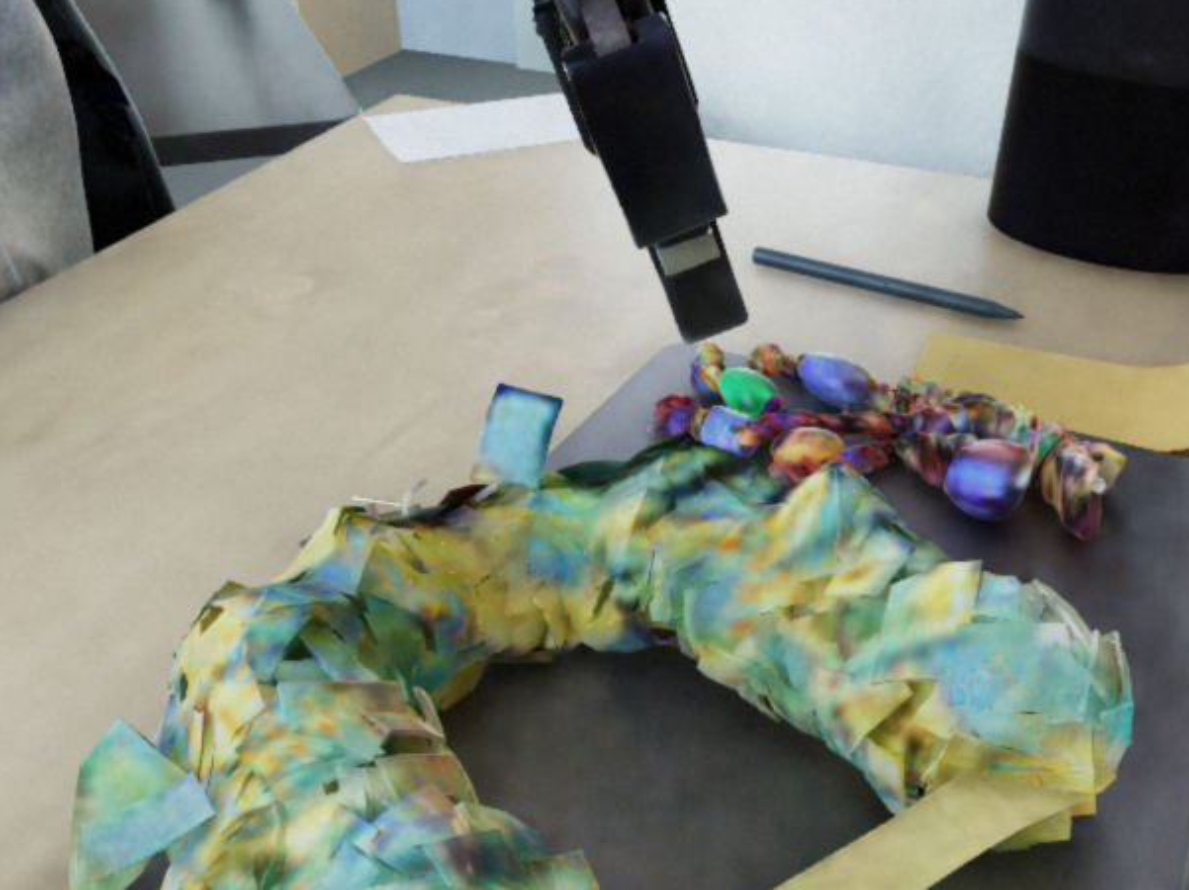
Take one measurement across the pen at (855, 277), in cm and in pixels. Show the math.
Physical size ≈ 14.4 cm
Endpoints: (751, 253), (1024, 317)
Size in pixels = √((1024 − 751)² + (317 − 253)²) = 280 px
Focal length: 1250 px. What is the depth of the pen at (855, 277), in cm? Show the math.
Depth = focal length × physical size / size in pixels = 1250 × 14.4 / 280 = 64.3 cm
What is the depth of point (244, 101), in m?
0.89
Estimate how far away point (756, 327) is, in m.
0.59
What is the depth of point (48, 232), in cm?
63.0
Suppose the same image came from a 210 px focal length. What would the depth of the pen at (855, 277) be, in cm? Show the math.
Depth = focal length × physical size / size in pixels = 210 × 14.4 / 280 = 10.8 cm
